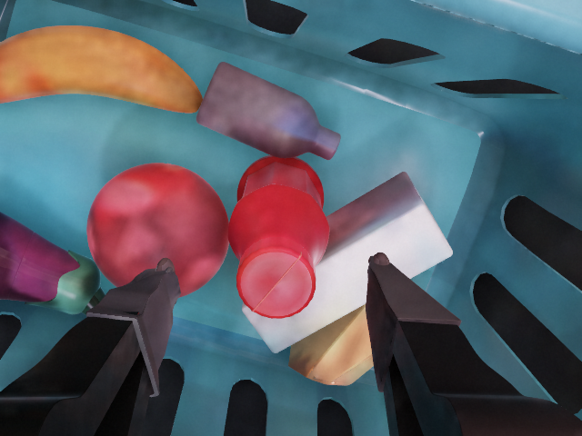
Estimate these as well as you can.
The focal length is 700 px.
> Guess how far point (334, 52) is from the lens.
about 21 cm
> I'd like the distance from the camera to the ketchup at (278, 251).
about 17 cm
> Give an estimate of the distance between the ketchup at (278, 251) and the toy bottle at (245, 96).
about 6 cm
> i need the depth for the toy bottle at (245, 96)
about 21 cm
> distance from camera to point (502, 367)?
about 22 cm
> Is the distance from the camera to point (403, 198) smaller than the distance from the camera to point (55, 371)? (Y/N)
N
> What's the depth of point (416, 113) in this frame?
about 24 cm
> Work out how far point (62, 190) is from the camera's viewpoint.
about 25 cm
